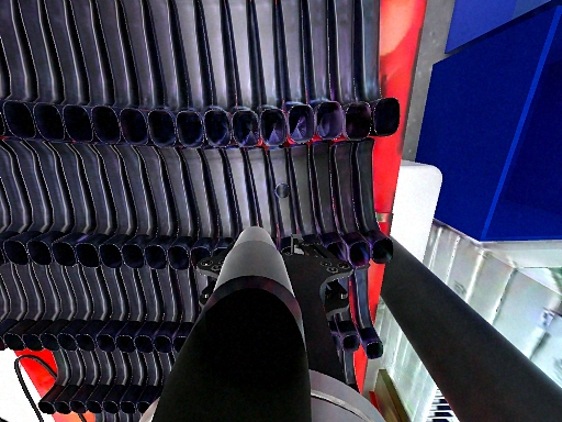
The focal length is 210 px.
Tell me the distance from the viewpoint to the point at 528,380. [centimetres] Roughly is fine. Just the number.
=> 25
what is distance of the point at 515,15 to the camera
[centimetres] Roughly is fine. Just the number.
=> 59
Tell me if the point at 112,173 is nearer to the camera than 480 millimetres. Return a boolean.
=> True
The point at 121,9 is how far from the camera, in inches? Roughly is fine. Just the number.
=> 8
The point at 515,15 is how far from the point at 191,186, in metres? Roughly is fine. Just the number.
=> 0.99
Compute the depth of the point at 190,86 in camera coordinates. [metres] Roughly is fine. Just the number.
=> 0.21
